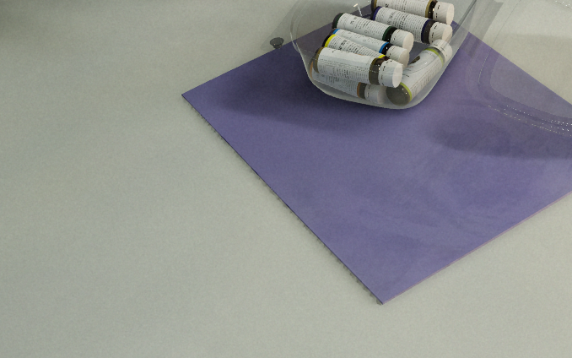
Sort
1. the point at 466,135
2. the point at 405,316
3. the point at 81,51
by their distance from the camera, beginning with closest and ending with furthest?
the point at 405,316 → the point at 466,135 → the point at 81,51

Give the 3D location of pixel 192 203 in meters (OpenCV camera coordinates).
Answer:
(-0.078, 0.021, 0.977)

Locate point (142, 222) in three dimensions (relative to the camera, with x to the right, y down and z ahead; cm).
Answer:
(-11.9, 3.6, 96.9)

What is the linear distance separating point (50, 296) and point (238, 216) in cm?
16.2

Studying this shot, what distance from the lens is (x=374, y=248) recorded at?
905 millimetres

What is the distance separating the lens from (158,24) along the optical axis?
1181mm

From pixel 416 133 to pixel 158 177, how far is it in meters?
0.225

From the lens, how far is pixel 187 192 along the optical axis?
0.988 metres

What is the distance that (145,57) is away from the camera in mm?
1142

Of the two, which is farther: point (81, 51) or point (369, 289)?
point (81, 51)

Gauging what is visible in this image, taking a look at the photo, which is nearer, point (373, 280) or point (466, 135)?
point (373, 280)

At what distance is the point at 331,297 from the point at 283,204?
113 millimetres

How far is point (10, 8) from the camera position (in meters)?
1.243

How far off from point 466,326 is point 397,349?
0.053 m

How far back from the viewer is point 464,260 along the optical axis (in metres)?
0.886

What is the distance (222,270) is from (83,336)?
0.116 metres

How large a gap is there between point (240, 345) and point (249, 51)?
14.30 inches

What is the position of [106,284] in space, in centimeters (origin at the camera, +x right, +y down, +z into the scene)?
(-14.0, 8.2, 92.2)

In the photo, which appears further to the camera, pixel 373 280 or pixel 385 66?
pixel 385 66

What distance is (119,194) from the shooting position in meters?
0.998

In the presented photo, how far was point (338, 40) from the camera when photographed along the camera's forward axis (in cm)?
105.4

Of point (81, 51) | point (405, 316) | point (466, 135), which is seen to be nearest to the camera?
point (405, 316)

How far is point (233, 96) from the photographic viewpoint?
107.3 cm
